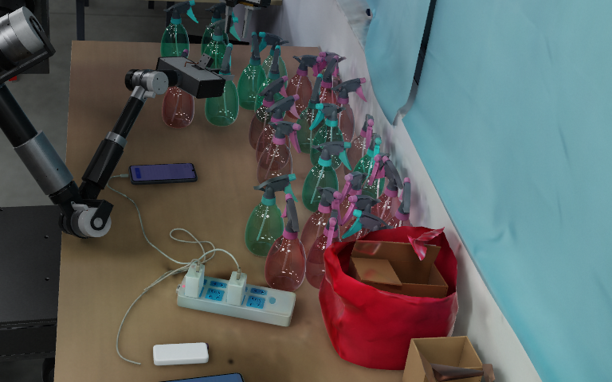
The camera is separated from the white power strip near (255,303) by 1.8 m.
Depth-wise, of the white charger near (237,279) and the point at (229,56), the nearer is the white charger near (237,279).
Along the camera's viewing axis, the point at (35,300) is 2.4 m out.
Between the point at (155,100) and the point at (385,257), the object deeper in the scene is the point at (155,100).
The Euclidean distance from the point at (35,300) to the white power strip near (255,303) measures 0.8 m.
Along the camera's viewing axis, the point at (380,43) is 2.4 m out.
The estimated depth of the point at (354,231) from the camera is 1.9 m.
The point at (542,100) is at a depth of 1.6 m.
